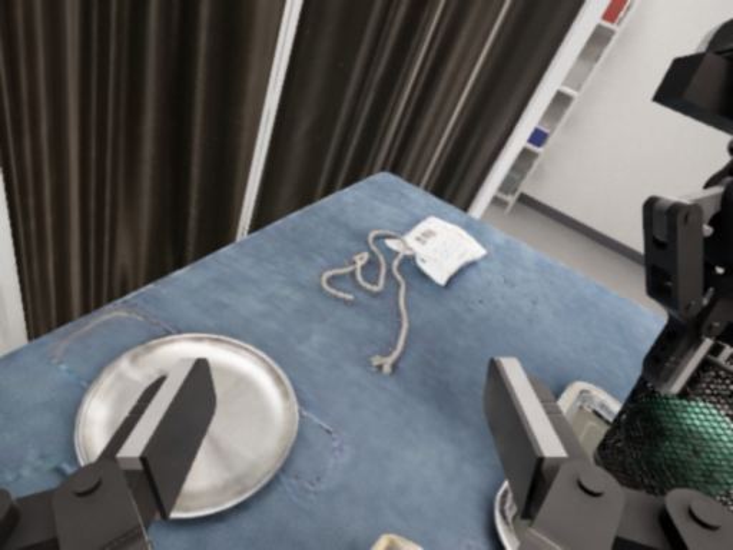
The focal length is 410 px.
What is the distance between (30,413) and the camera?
25.0 centimetres

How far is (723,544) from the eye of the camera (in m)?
0.071

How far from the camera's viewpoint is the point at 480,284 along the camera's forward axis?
585 millimetres

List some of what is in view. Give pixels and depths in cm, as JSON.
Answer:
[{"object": "rope", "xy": [394, 355], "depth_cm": 39.7}, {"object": "white snack bag", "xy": [428, 248], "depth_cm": 57.6}, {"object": "black mesh holder", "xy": [603, 460], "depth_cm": 26.5}]

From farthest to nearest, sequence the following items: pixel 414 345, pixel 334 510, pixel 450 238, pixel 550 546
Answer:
pixel 450 238 > pixel 414 345 > pixel 334 510 > pixel 550 546

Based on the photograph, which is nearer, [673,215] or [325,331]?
[673,215]

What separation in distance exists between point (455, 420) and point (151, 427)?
0.316m

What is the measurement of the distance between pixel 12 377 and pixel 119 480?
0.255 metres

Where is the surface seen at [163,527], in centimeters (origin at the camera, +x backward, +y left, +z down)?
(-22.9, 11.4, 14.2)

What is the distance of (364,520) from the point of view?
270 mm

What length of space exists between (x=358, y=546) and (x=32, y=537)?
0.735 ft

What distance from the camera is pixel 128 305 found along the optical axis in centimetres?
33.8

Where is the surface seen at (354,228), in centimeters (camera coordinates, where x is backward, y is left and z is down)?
(-58.2, 1.7, -6.7)

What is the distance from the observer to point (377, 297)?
472 mm

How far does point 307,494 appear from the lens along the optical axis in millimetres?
270

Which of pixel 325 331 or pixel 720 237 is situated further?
pixel 325 331

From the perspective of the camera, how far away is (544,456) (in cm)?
8.9
